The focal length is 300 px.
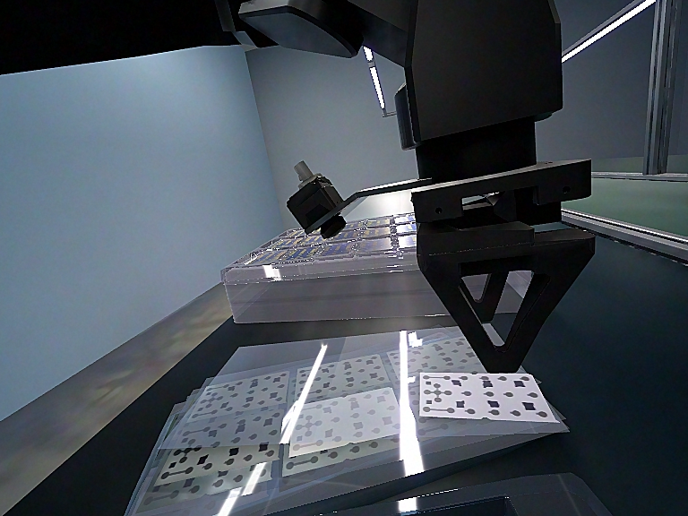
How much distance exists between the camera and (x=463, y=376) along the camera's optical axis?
224 millimetres

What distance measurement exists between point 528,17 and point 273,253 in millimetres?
417

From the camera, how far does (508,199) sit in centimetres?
15.6

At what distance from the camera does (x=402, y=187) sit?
152 mm

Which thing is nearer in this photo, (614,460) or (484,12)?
(484,12)

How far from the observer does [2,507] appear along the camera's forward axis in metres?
1.04

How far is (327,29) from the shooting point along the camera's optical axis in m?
0.14

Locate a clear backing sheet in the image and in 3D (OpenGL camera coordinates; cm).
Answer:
(298, 400), at (-3.4, -10.7, -22.9)

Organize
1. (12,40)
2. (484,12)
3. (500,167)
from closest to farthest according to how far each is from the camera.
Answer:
(484,12)
(500,167)
(12,40)

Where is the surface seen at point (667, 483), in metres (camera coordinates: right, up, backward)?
(0.161, -0.112, -0.151)

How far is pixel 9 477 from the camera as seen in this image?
116.6cm

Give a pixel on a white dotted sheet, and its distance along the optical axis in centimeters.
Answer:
[491, 390], 20.6 centimeters

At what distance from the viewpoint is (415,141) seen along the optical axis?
0.436ft

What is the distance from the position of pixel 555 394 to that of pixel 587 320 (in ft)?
0.41

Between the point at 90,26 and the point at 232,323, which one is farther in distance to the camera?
the point at 232,323

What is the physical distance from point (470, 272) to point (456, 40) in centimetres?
9.4

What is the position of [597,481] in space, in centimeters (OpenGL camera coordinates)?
(13.1, -11.5, -15.7)

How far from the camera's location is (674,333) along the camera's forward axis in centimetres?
25.6

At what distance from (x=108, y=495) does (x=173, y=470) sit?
0.05 metres
